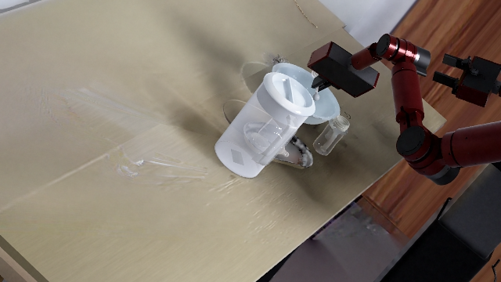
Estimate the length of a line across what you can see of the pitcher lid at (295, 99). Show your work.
Physical span: about 13.3 cm
Endpoints: (268, 72), (311, 115)
Apparent span = sqrt((311 - 268)^2 + (115 - 72)^2) = 61 px
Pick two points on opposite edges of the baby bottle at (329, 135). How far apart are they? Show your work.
Physical span: about 10.6 cm
Endpoints: (316, 151), (345, 118)
Apparent span = sqrt((345 - 316)^2 + (151 - 118)^2) = 44 px
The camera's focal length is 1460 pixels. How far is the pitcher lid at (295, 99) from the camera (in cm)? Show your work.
Distance = focal length * physical span / apparent span = 1460 * 13.3 / 61 = 318.3 cm
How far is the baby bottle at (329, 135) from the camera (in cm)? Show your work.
Distance = focal length * physical span / apparent span = 1460 * 10.6 / 44 = 351.7 cm
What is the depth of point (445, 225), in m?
3.567
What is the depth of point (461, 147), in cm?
313.5
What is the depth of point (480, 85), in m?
3.905
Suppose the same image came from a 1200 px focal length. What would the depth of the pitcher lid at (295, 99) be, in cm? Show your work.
Distance = focal length * physical span / apparent span = 1200 * 13.3 / 61 = 261.6 cm
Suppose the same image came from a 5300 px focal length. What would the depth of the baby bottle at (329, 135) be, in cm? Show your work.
Distance = focal length * physical span / apparent span = 5300 * 10.6 / 44 = 1276.8 cm
